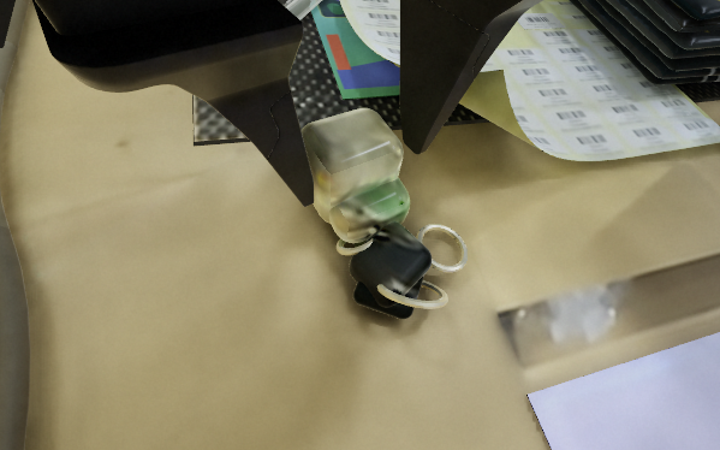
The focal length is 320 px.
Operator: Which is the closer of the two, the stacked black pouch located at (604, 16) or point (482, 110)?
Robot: Between point (482, 110) and the stacked black pouch located at (604, 16), the nearer to the camera turns out to be point (482, 110).
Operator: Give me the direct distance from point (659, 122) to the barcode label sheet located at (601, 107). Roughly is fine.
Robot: Straight-line distance, point (659, 122) to the barcode label sheet located at (601, 107): 0.04 meters.
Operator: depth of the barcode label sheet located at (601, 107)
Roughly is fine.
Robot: The z-distance from the camera to the barcode label sheet located at (601, 107) is 0.19 meters.
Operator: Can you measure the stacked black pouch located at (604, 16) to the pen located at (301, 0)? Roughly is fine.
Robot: The stacked black pouch located at (604, 16) and the pen located at (301, 0) sit about 0.22 meters from each other.
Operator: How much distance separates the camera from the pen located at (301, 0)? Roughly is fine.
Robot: In camera coordinates, the pen located at (301, 0) has a depth of 0.21 meters.
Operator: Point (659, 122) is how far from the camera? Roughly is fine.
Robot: The range from the camera to point (659, 122) is 0.19 meters.
